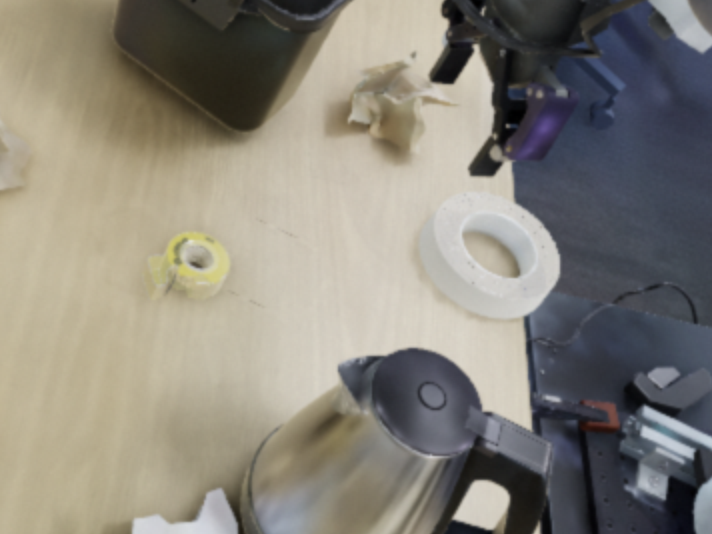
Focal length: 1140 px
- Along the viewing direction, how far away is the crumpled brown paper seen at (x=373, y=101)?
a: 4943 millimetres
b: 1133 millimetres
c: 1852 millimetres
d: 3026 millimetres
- b: 1133 millimetres
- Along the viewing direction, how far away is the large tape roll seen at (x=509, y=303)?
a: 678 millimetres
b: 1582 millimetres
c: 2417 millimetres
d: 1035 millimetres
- d: 1035 millimetres
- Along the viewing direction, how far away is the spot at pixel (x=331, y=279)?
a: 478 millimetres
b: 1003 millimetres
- b: 1003 millimetres
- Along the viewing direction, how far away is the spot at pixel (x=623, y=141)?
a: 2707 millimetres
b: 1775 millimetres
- a: 2707 millimetres
